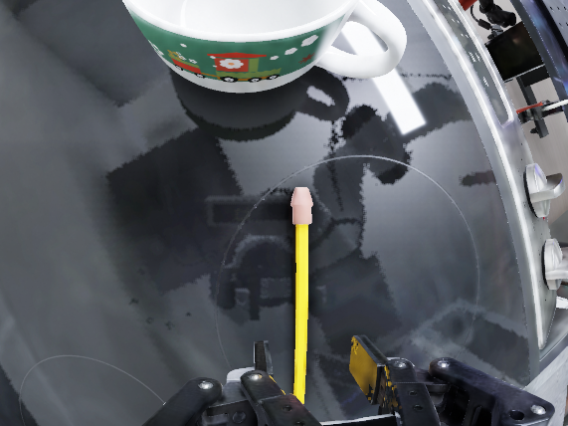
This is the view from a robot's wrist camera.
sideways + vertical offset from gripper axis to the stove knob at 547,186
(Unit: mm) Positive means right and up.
[+231, +105]
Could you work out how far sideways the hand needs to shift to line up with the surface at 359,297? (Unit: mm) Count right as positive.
+42
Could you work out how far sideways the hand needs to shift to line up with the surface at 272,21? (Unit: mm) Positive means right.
-17
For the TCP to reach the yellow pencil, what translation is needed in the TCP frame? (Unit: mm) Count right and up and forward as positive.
[-1, +80, +33]
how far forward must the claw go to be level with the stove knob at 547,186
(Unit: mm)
41
